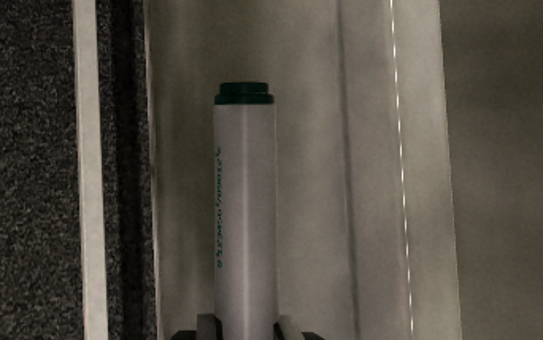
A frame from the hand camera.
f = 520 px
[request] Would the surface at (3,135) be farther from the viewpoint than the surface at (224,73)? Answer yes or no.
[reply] Yes.
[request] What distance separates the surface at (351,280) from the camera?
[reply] Roughly 19.6 centimeters.
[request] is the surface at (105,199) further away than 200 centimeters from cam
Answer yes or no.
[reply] No.
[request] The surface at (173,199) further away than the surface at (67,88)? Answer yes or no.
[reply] No.
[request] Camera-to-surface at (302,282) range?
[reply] The camera is 18.6 centimeters from the surface at (302,282).
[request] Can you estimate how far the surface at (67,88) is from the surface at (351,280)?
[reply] 67.0 centimeters or so.
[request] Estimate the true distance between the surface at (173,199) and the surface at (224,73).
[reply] Roughly 4.3 centimeters.
